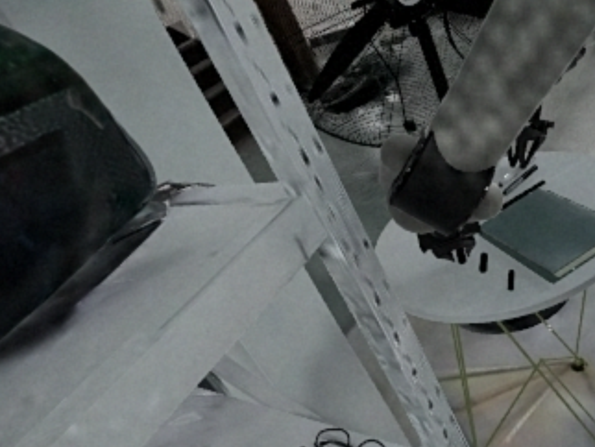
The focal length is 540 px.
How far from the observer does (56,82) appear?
1.792 feet

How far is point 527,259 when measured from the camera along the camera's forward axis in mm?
821

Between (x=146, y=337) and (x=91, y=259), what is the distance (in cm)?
23.5

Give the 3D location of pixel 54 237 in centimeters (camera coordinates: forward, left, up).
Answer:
(55.2, 21.4, -1.3)

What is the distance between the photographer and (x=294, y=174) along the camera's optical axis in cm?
50.5

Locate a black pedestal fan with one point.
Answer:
(405, 2)

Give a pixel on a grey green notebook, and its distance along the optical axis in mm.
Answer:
(553, 231), 818 mm

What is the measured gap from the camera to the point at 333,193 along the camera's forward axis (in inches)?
20.98

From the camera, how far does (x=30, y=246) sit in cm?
53.4

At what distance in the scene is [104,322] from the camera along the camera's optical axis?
1.580 ft

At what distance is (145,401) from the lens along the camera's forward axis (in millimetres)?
403

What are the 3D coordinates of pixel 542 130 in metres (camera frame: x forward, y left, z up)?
(1.006, -0.501, 0.189)

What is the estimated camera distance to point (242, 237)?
49.6 centimetres
